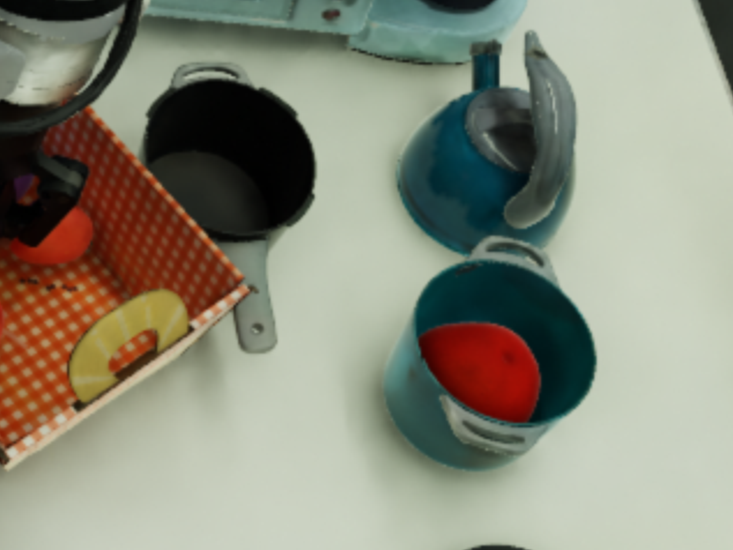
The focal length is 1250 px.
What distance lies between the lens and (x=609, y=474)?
83.8cm

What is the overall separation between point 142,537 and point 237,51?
394 mm

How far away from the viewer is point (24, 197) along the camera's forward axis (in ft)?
2.683

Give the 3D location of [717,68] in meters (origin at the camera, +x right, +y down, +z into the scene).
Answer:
(0.281, -0.168, 1.072)

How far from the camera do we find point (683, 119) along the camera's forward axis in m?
1.030

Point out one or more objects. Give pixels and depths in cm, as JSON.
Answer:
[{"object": "blue pot", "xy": [549, 324], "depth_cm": 82.2}, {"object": "blue toy kettle", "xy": [486, 206], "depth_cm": 86.9}]

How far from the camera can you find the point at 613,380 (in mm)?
879

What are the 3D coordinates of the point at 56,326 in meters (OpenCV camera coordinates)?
(-0.195, 0.033, 0.774)

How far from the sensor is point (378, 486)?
31.04 inches

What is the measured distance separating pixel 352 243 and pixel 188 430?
0.624 ft

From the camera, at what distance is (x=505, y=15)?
982mm

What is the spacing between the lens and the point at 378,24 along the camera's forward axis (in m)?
0.948

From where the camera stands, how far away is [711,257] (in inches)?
37.80
